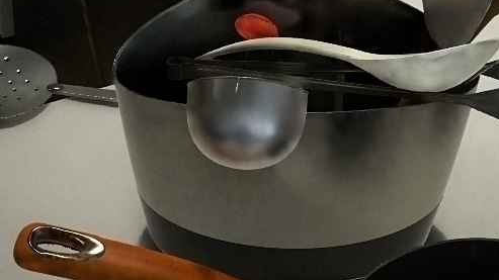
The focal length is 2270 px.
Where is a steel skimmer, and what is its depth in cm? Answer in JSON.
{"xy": [27, 102], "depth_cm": 147.2}
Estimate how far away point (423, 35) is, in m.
1.33
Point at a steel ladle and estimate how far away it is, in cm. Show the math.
Pixel: (219, 118)
Edges: (187, 119), (303, 126)
Size in the image = sqrt((303 - 187)^2 + (126 - 119)^2) = 116 px
Actual size: about 6.1 cm
Distance = focal length * actual size / size in the image = 2270 * 6.1 / 116 = 119.4 cm
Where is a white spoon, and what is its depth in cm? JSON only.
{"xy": [404, 70], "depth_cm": 126.3}
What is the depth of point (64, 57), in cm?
244.1
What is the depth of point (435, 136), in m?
1.31
